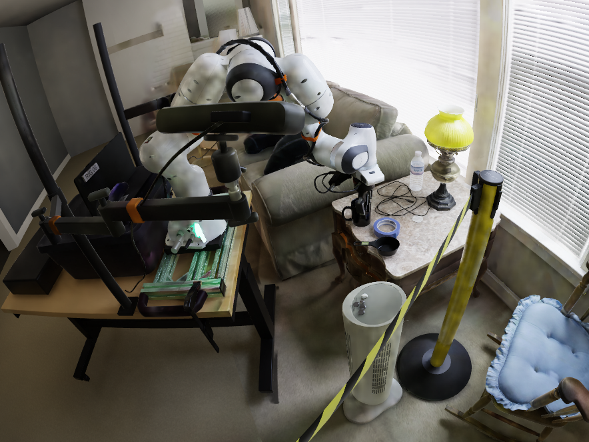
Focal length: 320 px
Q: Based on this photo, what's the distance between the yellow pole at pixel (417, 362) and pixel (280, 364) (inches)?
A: 25.4
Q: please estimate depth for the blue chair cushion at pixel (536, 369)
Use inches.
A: 29.5
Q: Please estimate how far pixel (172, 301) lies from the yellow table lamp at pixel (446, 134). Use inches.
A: 43.2
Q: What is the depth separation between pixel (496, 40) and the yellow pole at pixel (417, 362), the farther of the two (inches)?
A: 11.5
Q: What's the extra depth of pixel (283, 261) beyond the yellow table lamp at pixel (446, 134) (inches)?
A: 28.1
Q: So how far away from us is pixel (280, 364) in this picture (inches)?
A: 56.2
